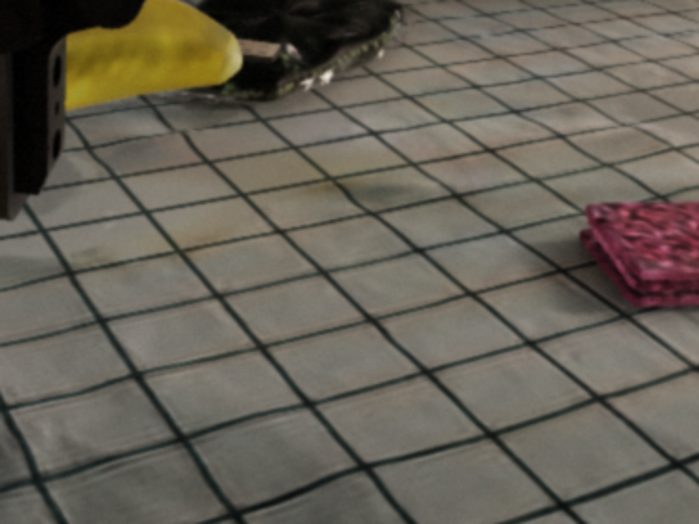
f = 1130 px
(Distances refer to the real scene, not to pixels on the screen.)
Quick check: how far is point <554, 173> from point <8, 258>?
About 27.4 centimetres

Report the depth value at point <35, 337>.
About 41.2 centimetres

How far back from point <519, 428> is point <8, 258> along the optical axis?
About 6.6 centimetres

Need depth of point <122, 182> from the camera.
About 52.6 centimetres

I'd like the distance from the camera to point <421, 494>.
About 35.7 centimetres

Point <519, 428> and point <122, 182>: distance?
About 23.3 centimetres

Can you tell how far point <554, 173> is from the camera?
About 57.7 centimetres

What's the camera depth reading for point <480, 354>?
About 42.7 centimetres

